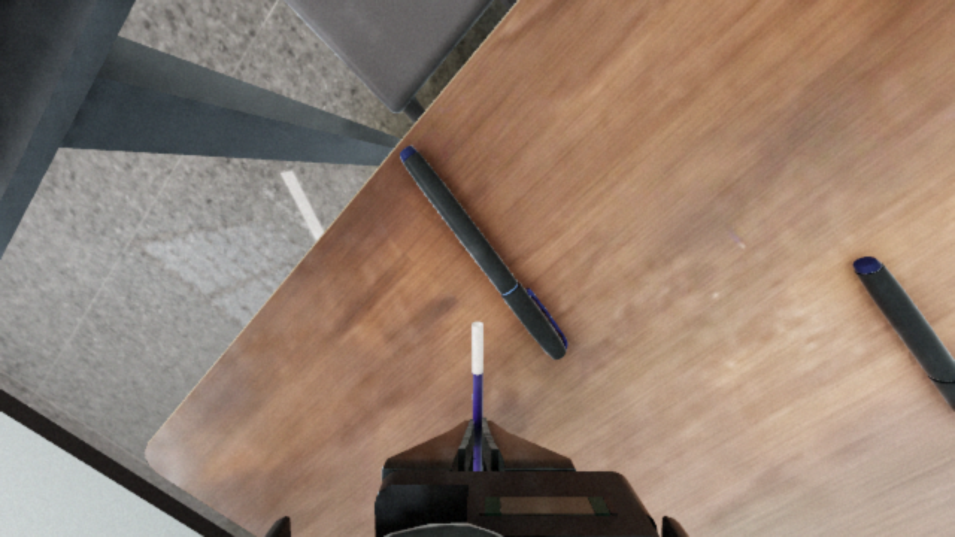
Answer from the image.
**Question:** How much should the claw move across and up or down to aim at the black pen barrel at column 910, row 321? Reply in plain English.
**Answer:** 23.6 cm right and 5.7 cm up.

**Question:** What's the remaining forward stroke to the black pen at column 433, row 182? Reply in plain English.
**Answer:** 0.5 cm from the fingertips.

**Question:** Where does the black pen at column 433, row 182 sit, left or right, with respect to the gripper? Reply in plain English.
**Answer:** Confirmed: left.

